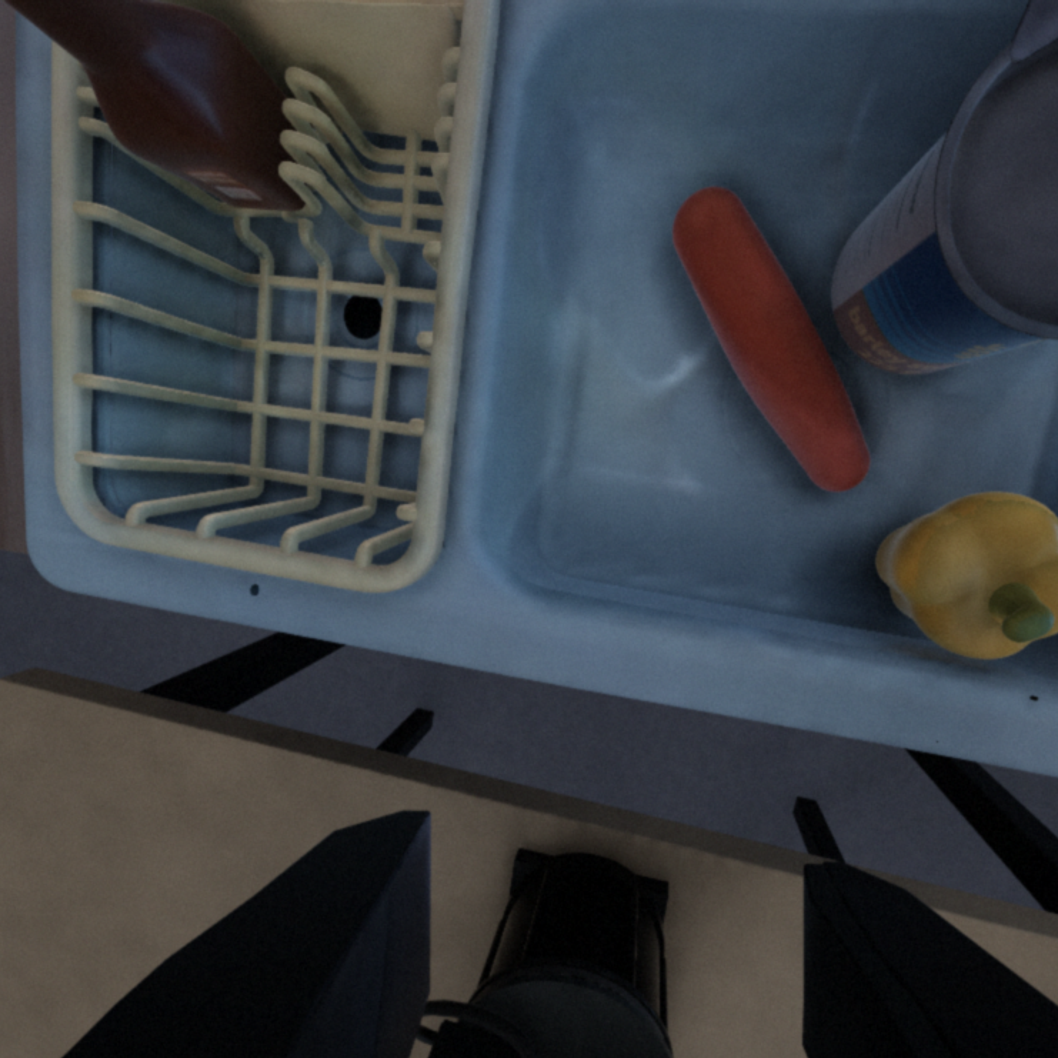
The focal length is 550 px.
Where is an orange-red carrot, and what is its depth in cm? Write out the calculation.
Position in the image: (730, 243)
Edge pixels: (695, 191), (845, 491)
Apparent size = sqrt((845 - 695)^2 + (491 - 191)^2) = 335 px
True size: about 11.1 cm
Distance from the camera = focal length * true size / apparent size = 550 * 11.1 / 335 = 18.2 cm
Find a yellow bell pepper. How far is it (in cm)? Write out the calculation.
Position in the image: (971, 560)
Edge pixels: (947, 504), (1020, 650)
Apparent size = sqrt((1020 - 947)^2 + (650 - 504)^2) = 163 px
True size: about 4.7 cm
Distance from the camera = focal length * true size / apparent size = 550 * 4.7 / 163 = 15.9 cm
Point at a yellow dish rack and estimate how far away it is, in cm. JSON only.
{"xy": [307, 49], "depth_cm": 16.5}
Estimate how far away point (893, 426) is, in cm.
20.5
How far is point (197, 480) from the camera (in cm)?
22.4
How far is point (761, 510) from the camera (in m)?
0.216
